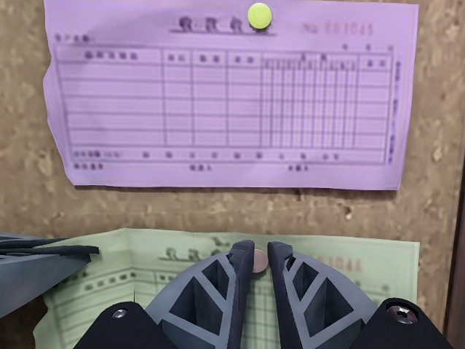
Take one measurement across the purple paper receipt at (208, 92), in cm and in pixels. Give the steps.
Real span ≈ 16.9 cm
Edges: (43, 91), (412, 95)
Apparent span = √((412 - 43)² + (95 - 91)²) = 369 px
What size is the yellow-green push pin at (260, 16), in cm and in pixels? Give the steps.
Real span ≈ 1.1 cm
Edges: (247, 16), (271, 16)
Apparent span = 271 - 247 = 24 px
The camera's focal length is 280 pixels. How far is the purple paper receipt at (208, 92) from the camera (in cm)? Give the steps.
Distance from the camera = focal length × real span / apparent span = 280 × 16.9 / 369 = 12.8 cm
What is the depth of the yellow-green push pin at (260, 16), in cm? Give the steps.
Distance from the camera = focal length × real span / apparent span = 280 × 1.1 / 24 = 12.8 cm
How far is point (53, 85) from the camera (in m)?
0.123
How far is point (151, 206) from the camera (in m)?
0.139
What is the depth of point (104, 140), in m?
0.130
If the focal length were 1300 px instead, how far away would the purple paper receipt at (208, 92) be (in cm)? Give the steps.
Distance from the camera = focal length × real span / apparent span = 1300 × 16.9 / 369 = 59.5 cm
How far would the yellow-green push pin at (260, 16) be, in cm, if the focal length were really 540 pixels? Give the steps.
Distance from the camera = focal length × real span / apparent span = 540 × 1.1 / 24 = 24.8 cm
